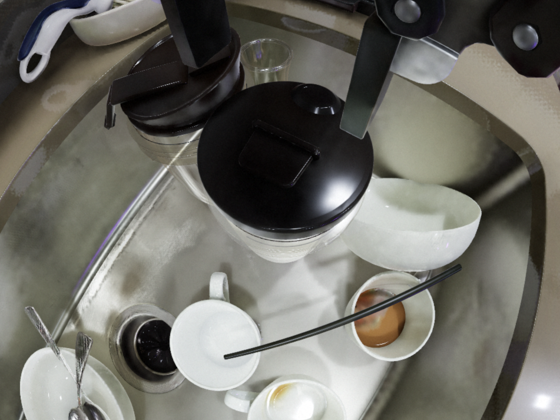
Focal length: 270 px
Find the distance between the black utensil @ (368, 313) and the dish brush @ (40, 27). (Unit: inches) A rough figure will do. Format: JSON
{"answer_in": 16}
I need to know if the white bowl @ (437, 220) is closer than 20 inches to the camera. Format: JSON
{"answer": true}
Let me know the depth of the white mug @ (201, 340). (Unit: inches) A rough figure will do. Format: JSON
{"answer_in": 9}
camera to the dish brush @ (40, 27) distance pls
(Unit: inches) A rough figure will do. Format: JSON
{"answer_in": 5}
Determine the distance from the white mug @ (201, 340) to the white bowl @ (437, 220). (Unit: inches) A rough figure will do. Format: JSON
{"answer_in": 12}
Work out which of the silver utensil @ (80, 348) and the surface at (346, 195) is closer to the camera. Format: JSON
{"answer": "surface at (346, 195)"}
